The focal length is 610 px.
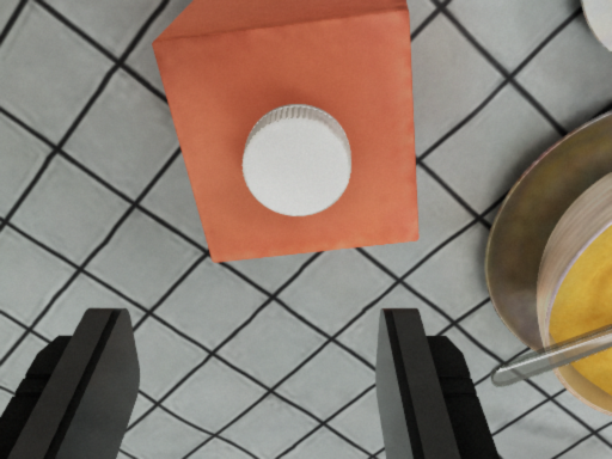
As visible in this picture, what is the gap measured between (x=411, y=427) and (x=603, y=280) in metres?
0.16

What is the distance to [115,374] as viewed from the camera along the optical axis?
0.361 feet

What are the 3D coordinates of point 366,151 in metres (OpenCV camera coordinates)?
(0.017, -0.022, 0.171)

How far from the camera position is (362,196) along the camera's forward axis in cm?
17.9

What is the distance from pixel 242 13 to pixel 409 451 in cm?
13.2

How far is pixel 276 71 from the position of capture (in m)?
0.16

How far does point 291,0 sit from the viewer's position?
18.3cm

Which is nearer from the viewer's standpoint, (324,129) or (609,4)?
(324,129)

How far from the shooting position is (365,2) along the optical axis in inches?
6.53

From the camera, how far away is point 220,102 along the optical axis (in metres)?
0.17

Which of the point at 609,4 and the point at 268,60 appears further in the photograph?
the point at 609,4

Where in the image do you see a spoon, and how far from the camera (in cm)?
(581, 348), 22.1 cm

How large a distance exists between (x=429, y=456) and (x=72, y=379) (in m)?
0.06

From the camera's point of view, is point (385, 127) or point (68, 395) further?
point (385, 127)

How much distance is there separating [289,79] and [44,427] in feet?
0.35

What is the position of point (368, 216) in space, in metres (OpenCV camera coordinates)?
(0.019, -0.004, 0.182)

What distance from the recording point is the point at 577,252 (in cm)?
20.2

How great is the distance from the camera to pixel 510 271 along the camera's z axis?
0.887 feet
